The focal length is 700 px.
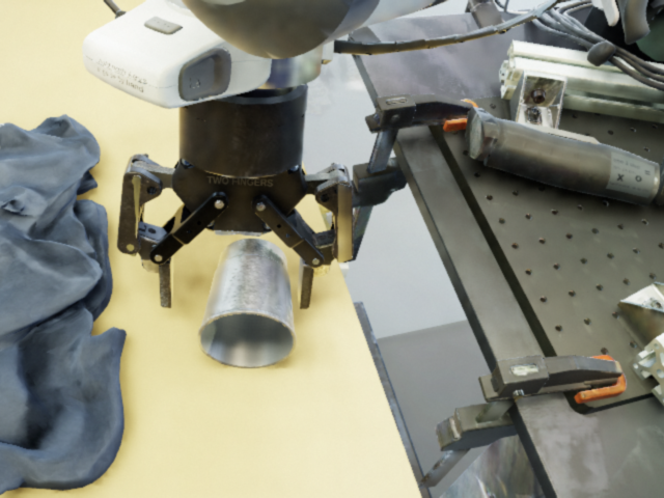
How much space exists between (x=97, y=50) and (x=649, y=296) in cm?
43.4

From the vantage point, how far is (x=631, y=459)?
1.588ft

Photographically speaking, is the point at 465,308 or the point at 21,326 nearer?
the point at 21,326

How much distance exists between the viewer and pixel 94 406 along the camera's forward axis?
440 mm

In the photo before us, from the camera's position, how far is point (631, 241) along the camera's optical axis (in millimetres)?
584

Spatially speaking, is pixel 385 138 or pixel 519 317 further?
pixel 385 138

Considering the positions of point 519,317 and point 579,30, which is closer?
point 519,317

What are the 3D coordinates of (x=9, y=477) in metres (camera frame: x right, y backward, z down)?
(-0.186, -0.402, 0.132)

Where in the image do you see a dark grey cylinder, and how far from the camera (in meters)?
(493, 145), 0.578 meters

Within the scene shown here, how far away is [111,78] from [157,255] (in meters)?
0.139

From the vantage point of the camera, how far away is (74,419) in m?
0.429

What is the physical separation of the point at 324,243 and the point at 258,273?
4.8cm

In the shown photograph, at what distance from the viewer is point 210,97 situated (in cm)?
34.6

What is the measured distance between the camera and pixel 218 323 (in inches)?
19.04

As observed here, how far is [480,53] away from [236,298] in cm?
42.3

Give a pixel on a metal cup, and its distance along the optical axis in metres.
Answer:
(231,311), 0.431 metres

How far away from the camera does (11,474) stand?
0.403 m

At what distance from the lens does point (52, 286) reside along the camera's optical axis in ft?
1.547

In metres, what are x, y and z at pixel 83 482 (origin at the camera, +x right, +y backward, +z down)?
(-0.148, -0.415, 0.139)
